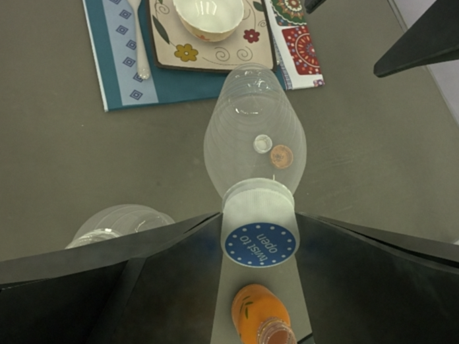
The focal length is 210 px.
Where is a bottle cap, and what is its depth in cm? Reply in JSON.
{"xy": [245, 224], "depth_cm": 7.2}
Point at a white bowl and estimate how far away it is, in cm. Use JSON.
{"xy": [201, 9], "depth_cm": 37.4}
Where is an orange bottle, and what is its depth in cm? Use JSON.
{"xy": [270, 330], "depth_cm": 21.8}
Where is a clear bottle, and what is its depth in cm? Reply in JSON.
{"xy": [266, 136], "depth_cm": 10.2}
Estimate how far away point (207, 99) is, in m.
0.37
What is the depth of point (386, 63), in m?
0.18
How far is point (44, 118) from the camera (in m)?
0.30
